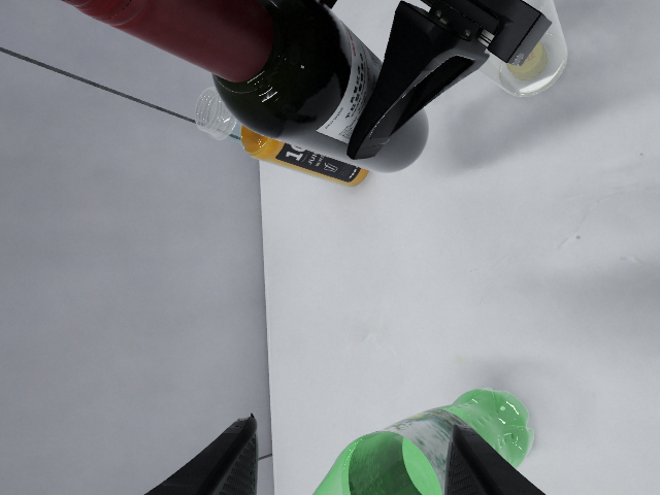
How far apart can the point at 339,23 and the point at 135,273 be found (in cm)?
35.2

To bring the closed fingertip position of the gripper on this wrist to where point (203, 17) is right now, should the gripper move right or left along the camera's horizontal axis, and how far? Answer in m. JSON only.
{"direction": "left", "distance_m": 0.043}

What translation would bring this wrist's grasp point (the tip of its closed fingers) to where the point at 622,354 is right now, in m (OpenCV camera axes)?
(0.201, 0.019, 0.173)

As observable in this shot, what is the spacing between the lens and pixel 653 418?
274 mm

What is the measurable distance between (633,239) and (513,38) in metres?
0.215

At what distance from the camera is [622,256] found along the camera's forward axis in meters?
0.294

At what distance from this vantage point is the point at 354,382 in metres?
0.445

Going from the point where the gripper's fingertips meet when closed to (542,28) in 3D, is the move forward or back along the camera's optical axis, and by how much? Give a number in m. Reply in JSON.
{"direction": "forward", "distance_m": 0.040}

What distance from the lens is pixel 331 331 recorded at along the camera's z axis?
18.61 inches

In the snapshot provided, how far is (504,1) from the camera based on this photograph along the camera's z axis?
0.491ft

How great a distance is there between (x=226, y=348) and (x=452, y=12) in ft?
1.412

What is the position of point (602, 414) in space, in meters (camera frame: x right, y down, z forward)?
(0.196, 0.119, 0.294)

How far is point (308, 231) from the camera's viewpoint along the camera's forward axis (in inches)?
20.12

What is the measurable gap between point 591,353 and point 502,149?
7.01 inches

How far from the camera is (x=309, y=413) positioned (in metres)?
0.484

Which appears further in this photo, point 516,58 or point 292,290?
point 292,290

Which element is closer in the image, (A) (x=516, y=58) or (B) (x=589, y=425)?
(A) (x=516, y=58)

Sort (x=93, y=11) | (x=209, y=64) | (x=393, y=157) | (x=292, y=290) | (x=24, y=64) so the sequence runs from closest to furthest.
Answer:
(x=93, y=11) < (x=209, y=64) < (x=393, y=157) < (x=24, y=64) < (x=292, y=290)

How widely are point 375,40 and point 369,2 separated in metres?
0.050

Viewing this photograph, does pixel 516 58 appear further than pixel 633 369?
No

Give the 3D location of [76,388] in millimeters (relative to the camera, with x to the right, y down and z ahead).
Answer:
(-222, 124, 383)

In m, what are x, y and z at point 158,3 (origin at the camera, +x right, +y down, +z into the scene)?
(-0.045, -0.065, 0.115)

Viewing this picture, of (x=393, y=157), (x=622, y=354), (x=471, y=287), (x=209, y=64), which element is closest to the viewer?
(x=209, y=64)

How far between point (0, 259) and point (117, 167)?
5.27 inches

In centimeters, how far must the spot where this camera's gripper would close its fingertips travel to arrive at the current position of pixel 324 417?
37.7

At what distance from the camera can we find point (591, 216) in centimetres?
31.0

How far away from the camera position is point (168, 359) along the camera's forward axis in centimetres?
44.8
